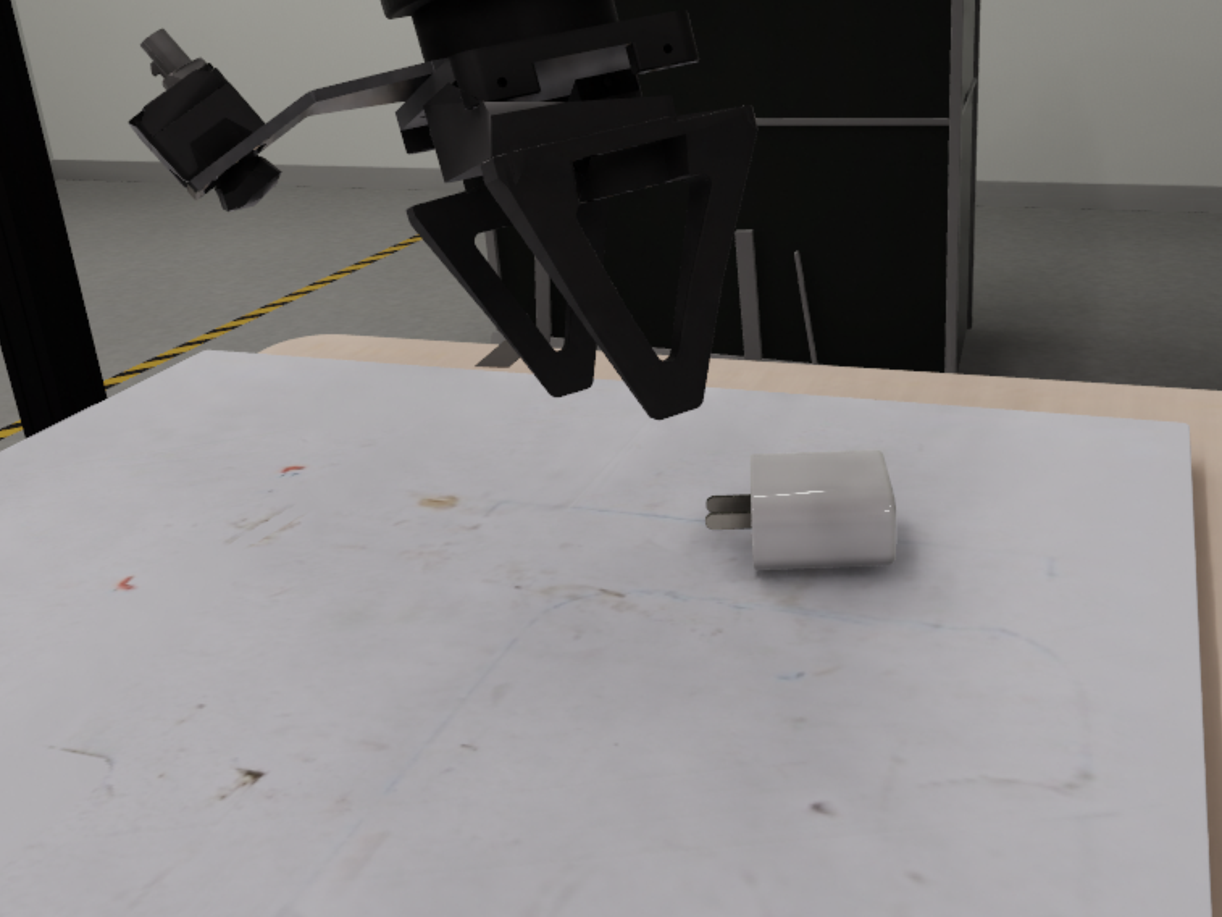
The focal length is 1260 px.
Length of the white usb charger plug at (796, 522)? Tell me briefly. Best guess, 6.5 cm.
How far from the camera would you say the white usb charger plug at (796, 522) is? Tell me briefly. Somewhere near 41.9 cm.
